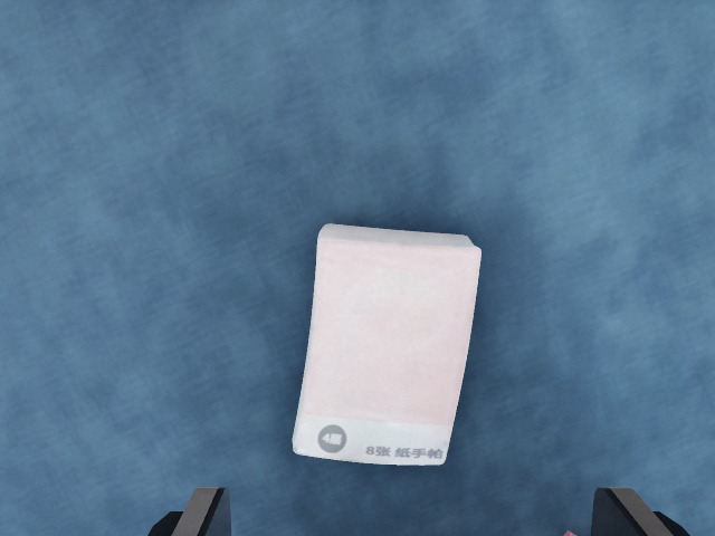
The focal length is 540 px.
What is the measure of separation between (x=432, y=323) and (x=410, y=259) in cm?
2.2

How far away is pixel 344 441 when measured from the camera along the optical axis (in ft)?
0.586

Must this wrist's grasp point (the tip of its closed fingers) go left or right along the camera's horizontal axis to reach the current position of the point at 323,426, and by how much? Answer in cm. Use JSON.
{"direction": "left", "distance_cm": 2.4}

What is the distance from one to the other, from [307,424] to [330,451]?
1.2 cm

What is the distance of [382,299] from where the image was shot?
170mm

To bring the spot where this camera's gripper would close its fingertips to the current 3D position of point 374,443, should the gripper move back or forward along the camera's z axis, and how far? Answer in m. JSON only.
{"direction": "forward", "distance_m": 0.047}

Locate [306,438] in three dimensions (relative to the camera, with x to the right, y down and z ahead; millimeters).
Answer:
(-17, 57, 178)

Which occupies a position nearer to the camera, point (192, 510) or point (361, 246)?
point (192, 510)

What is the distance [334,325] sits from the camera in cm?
17.1

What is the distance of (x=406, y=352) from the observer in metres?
0.173

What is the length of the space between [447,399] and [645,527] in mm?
75

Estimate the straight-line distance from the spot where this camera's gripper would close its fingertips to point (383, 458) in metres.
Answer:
0.048

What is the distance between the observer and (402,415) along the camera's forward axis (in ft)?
0.581

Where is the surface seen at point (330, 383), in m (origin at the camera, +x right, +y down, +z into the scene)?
(-0.009, 0.038, 0.175)

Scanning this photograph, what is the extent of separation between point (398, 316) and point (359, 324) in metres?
0.013

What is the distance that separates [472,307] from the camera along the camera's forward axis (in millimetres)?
171

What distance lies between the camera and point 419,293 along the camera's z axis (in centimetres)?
17.0

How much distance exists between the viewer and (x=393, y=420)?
17.7cm

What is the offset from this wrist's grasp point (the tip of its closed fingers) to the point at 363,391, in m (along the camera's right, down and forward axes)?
(-0.011, -0.018, 0.043)

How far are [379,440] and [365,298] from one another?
0.049 m

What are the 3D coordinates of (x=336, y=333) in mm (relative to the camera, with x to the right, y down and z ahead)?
(-7, 21, 172)

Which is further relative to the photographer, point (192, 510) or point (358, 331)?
point (358, 331)

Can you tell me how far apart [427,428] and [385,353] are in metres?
0.029

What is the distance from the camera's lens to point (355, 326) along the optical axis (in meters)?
0.172
